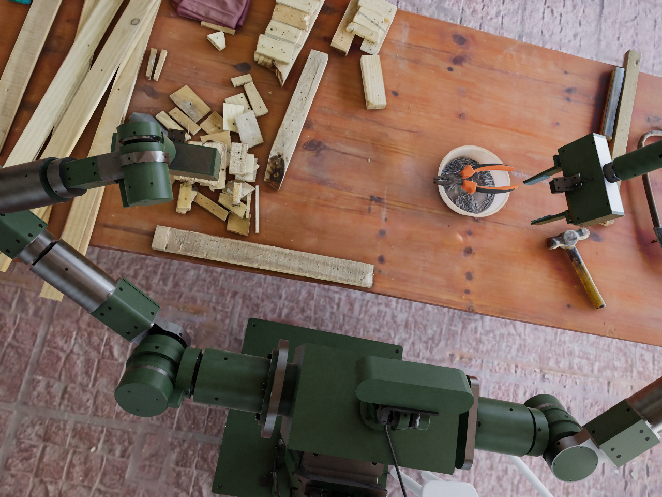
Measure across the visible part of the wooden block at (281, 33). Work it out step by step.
Actual span ≈ 9.3 cm
Edges: (267, 26), (303, 44)
Apparent span = √((303 - 267)² + (44 - 26)²) = 40 px
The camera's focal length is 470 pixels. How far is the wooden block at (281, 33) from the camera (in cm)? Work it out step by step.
Depth = focal length × actual span / apparent span = 470 × 9.3 / 40 = 109.3 cm
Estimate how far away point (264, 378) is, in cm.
78.4
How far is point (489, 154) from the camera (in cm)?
110.8
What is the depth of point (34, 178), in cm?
58.5
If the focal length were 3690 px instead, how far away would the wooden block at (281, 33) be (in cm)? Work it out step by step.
Depth = focal length × actual span / apparent span = 3690 × 9.3 / 40 = 857.9 cm
